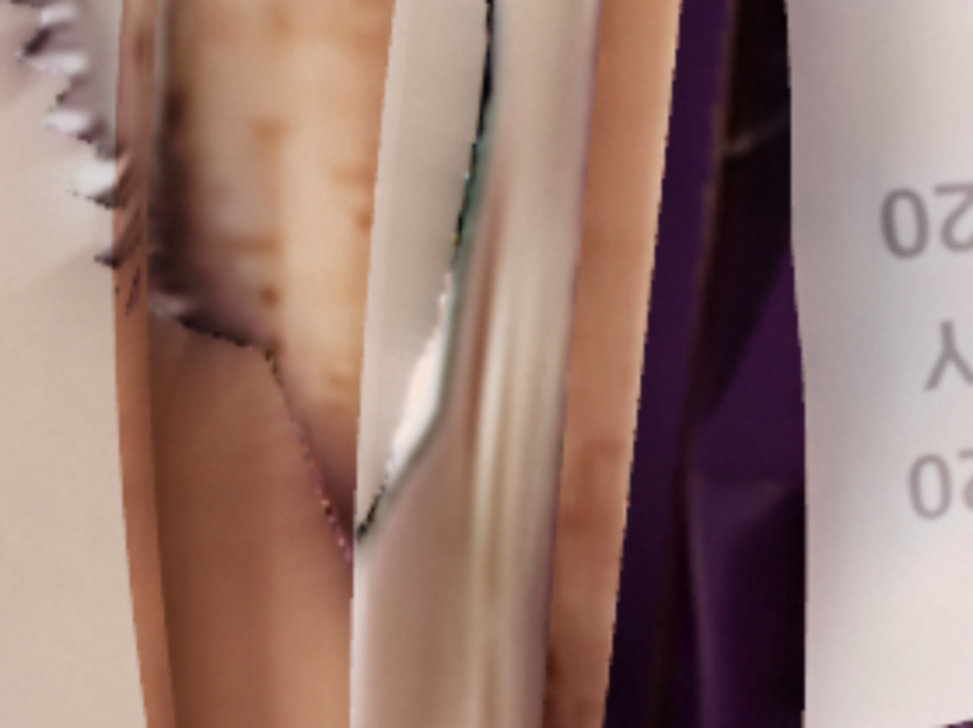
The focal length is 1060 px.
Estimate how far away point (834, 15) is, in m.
0.115
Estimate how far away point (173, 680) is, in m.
0.127
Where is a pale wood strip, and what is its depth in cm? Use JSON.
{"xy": [495, 120], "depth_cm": 9.7}
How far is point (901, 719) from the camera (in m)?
0.136
